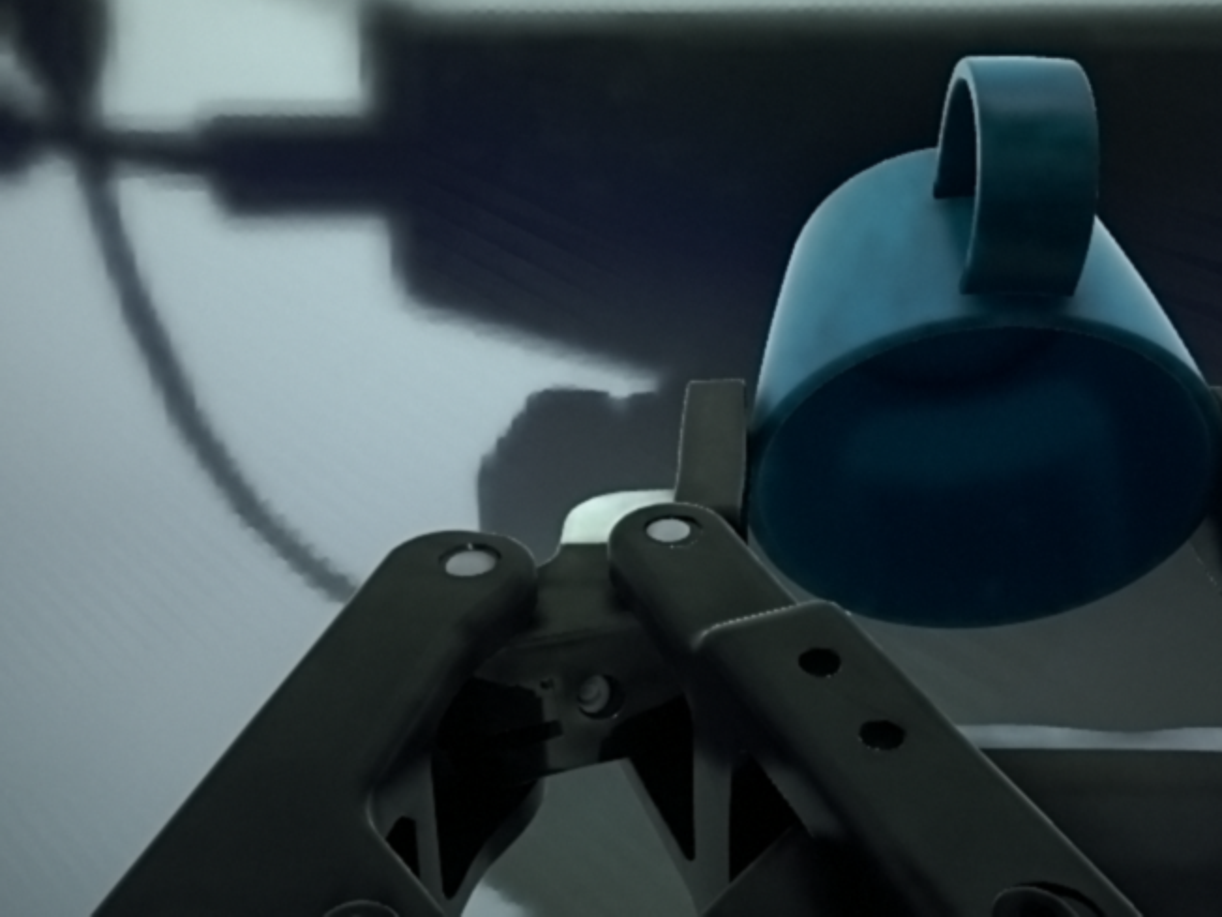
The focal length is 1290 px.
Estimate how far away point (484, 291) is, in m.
0.212
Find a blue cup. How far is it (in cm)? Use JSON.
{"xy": [900, 392], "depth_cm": 19.9}
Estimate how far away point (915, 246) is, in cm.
15.1
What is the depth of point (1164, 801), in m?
0.091
